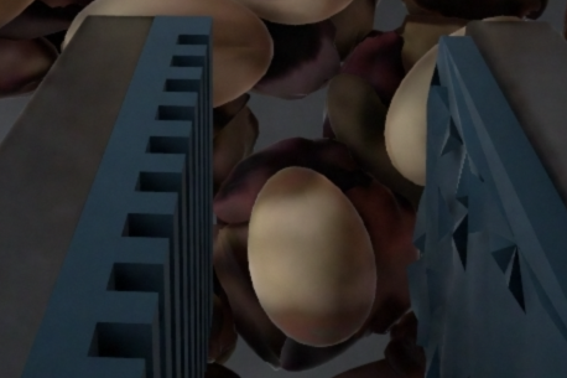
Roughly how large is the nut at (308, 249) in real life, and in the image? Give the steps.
Actual size ≈ 1.6 cm
Edges: (288, 167), (332, 344)
Apparent size = √((332 - 288)² + (344 - 167)²) = 182 px
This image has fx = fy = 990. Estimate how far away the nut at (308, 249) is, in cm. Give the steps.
Depth = focal length · actual size / apparent size = 990 · 1.6 / 182 = 8.7 cm
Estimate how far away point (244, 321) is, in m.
0.099
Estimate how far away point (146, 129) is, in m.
0.051
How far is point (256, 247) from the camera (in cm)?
8.9
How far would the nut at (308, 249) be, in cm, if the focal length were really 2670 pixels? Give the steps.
Depth = focal length · actual size / apparent size = 2670 · 1.6 / 182 = 23.5 cm
